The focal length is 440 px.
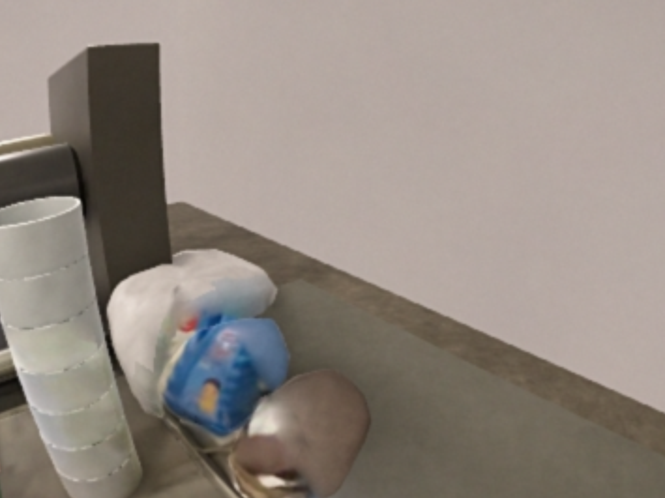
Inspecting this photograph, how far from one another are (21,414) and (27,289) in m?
0.366

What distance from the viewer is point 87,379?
371mm

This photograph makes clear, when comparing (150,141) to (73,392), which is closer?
(73,392)

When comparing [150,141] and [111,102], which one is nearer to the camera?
[111,102]

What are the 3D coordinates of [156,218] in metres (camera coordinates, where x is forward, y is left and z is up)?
(0.700, 0.295, 0.054)

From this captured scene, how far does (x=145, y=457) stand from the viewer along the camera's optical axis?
1.603ft

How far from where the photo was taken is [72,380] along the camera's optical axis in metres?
0.358

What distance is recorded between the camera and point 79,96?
2.017ft

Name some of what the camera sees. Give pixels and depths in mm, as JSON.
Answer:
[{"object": "segmented white cylinder", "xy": [15, 238], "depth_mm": 304}]

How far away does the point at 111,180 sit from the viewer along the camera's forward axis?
0.629 metres

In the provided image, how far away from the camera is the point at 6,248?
30.4 centimetres

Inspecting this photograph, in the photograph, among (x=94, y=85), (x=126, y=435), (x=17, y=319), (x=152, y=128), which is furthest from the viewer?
(x=152, y=128)

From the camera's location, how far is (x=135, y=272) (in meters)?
0.698

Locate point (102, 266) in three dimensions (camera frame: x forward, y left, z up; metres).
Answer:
(0.688, 0.395, -0.027)

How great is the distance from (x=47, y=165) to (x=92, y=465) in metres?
0.484

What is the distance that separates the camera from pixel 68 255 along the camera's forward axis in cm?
34.5

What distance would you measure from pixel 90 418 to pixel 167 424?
188 millimetres

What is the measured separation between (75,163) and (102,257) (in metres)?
0.166
